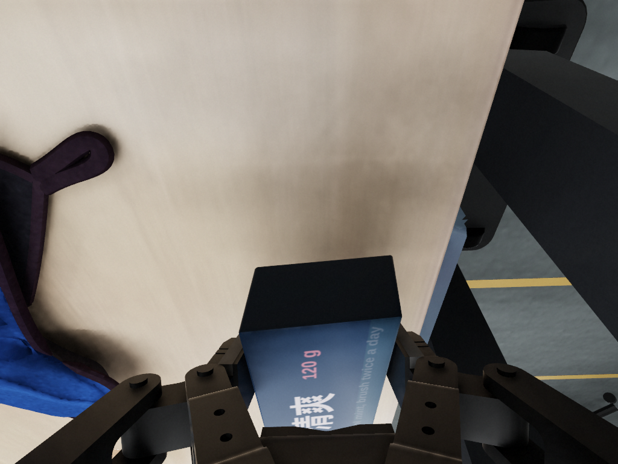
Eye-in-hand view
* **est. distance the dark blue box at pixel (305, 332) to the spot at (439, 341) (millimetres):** 686
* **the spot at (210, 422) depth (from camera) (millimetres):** 72
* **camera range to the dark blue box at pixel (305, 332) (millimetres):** 108
